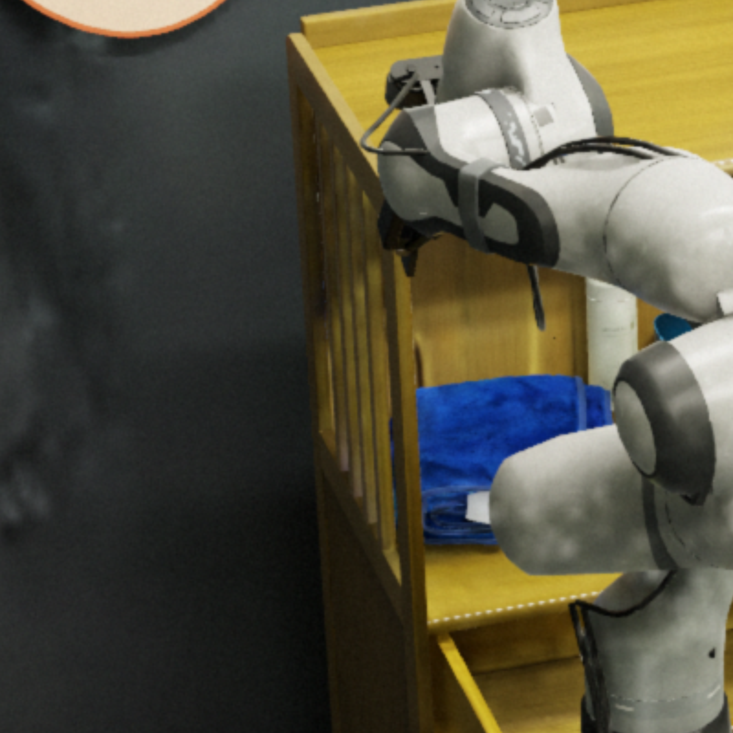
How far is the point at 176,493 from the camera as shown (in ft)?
14.107

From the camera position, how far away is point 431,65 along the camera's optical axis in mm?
3327

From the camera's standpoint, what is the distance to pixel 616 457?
304.9cm

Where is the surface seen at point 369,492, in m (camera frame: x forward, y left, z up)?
(3.815, -0.003, -0.118)

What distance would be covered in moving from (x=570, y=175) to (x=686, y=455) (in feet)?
0.893

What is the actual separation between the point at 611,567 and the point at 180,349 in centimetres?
123.1

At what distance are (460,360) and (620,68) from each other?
410 mm

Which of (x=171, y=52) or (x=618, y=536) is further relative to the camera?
(x=171, y=52)

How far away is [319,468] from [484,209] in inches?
41.67

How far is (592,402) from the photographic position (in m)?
3.903

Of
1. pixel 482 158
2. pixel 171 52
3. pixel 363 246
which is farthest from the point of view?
pixel 171 52

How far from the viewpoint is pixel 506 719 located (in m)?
3.799

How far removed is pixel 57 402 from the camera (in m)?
4.231

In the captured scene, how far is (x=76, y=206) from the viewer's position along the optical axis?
163.91 inches

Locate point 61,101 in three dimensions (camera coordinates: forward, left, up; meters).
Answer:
(4.119, 0.310, 0.269)

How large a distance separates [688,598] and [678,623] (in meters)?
0.021

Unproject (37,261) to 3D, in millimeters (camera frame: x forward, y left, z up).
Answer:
(4173, 338, 108)

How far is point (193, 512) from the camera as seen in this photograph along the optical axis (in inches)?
169.79

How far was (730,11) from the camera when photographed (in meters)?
3.879

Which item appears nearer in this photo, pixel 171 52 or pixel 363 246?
pixel 363 246

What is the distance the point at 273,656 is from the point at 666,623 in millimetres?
1286

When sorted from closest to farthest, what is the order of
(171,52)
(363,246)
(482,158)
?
(482,158) → (363,246) → (171,52)

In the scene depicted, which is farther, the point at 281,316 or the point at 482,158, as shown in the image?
the point at 281,316
